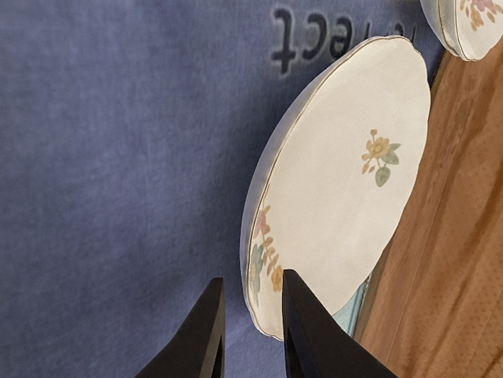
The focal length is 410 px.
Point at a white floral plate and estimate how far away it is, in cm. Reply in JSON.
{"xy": [336, 156], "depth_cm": 15.9}
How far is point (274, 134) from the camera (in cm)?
11.2
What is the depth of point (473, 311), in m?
0.317
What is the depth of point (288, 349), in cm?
9.9
